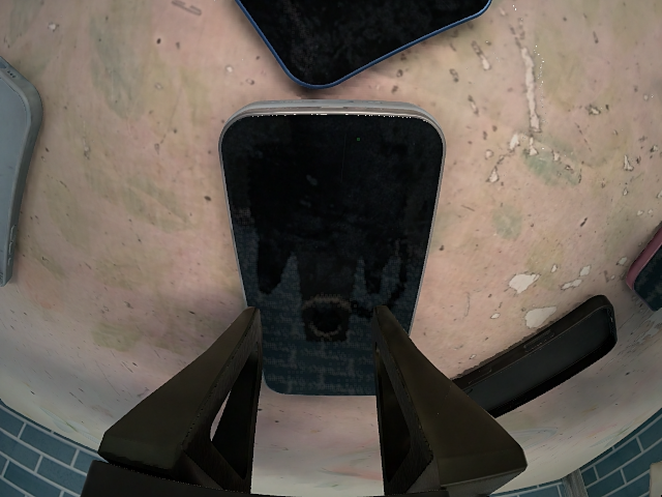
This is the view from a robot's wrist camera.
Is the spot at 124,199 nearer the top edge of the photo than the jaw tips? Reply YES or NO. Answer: YES
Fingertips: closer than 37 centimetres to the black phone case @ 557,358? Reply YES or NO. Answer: YES
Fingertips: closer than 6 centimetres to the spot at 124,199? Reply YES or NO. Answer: NO
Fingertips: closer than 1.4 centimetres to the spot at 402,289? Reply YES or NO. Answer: NO
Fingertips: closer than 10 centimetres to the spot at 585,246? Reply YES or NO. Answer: NO
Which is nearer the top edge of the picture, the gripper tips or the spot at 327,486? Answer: the gripper tips
